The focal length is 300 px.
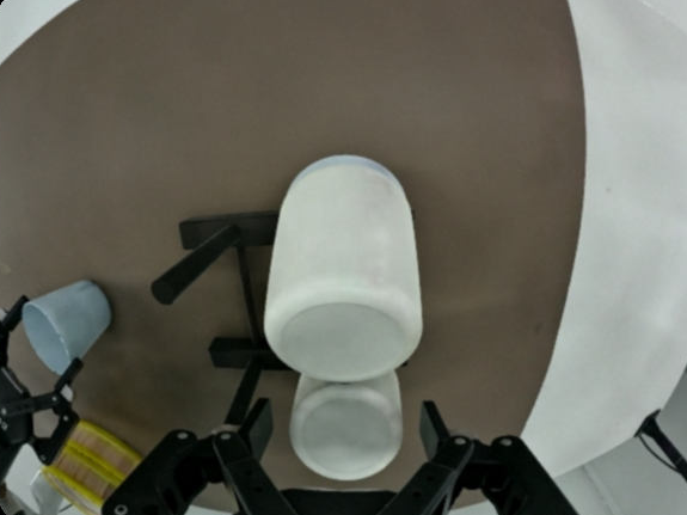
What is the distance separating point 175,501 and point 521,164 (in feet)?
0.964

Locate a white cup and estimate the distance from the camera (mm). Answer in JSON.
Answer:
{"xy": [342, 286], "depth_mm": 88}

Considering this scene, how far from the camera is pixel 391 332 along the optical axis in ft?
0.323

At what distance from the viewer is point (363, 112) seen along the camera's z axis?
19.5 cm

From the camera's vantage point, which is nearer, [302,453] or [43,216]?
[302,453]

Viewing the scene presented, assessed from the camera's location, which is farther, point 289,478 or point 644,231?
point 289,478

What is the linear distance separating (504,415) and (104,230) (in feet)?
1.578

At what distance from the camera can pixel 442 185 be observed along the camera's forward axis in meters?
0.210

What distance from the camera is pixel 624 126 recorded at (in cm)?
18.4

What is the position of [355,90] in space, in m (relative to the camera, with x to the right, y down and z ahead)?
(0.008, -0.118, 0.189)

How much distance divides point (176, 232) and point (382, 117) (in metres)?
0.187

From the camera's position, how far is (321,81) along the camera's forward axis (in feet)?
0.614

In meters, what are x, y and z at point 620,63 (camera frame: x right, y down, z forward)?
(0.279, -0.198, 0.162)

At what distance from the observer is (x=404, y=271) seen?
0.335 feet

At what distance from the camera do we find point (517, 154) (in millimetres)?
200

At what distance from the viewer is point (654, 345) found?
0.275m

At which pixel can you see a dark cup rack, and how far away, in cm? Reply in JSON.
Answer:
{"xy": [224, 237], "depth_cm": 17.5}

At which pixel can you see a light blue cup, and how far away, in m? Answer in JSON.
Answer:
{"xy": [73, 316], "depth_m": 0.187}

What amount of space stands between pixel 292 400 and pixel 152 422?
22.3 cm

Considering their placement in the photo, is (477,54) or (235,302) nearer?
(477,54)
